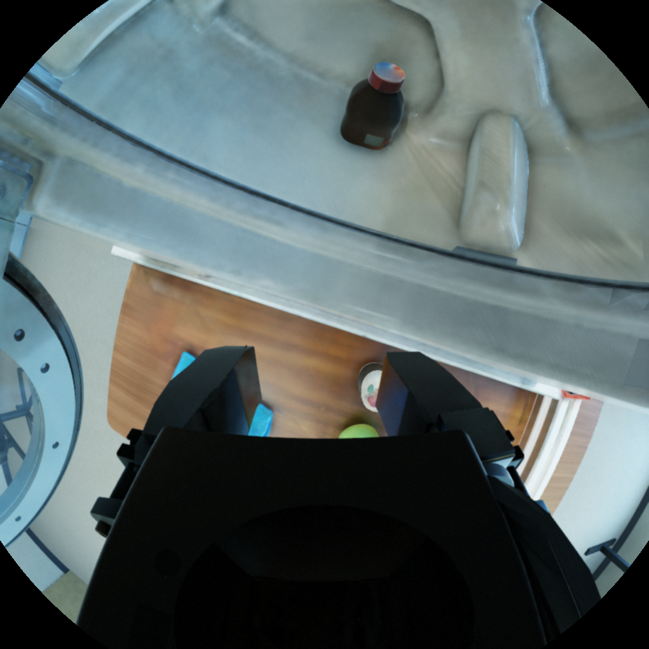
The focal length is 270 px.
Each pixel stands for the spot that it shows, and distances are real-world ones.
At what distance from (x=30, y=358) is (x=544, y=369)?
0.846 feet

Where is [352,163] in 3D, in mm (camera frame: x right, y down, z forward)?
(14, -84, 122)

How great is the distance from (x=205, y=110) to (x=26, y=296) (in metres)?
0.124

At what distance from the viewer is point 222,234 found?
125 millimetres

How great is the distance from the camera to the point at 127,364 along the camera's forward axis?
0.235 meters

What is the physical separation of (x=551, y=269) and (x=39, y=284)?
235 millimetres

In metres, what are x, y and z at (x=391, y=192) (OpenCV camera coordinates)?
(0.034, -0.067, 0.122)

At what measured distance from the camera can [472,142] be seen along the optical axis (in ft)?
0.338

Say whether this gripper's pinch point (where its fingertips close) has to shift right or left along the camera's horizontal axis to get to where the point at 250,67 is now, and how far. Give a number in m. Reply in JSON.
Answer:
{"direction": "left", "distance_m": 0.037}

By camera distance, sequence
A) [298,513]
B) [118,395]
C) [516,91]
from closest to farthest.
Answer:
[298,513] → [516,91] → [118,395]

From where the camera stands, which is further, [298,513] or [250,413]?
[250,413]

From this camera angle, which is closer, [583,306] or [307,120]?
[583,306]

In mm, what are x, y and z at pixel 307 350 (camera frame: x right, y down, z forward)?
(-15, 22, 227)

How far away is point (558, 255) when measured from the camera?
82 mm

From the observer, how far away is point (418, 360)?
0.079 m

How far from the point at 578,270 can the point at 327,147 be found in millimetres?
133

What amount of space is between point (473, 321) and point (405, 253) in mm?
47

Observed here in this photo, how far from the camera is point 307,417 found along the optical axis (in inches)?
8.91

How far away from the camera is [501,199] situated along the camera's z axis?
8.2 centimetres

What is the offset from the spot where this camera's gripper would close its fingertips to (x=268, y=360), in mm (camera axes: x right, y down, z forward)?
(-46, 15, 136)

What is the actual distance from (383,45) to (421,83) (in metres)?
0.030

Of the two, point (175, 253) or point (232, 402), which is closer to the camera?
point (232, 402)

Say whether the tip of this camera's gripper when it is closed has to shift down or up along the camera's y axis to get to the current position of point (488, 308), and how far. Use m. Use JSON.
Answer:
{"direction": "up", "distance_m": 0.024}

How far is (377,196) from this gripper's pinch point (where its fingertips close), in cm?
9.1

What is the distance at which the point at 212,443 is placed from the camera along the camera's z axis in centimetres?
1.8

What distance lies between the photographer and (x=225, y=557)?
0.092 feet

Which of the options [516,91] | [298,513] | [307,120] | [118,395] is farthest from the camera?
[118,395]
